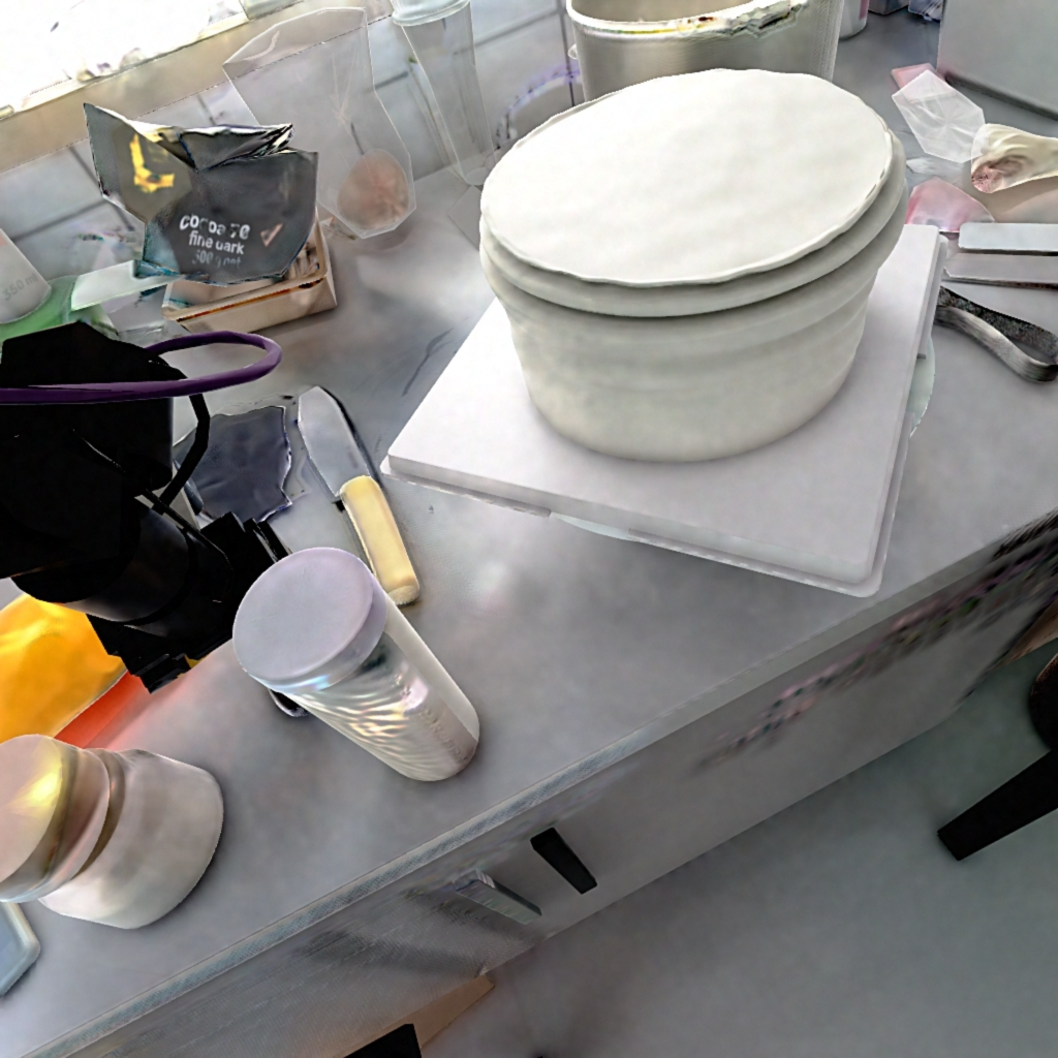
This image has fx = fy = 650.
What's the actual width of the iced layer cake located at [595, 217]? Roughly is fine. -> The physical width of the iced layer cake located at [595, 217] comes out to 19 centimeters.
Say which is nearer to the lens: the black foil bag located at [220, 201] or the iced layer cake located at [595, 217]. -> The black foil bag located at [220, 201] and the iced layer cake located at [595, 217] differ in depth, and the closer of them is the iced layer cake.
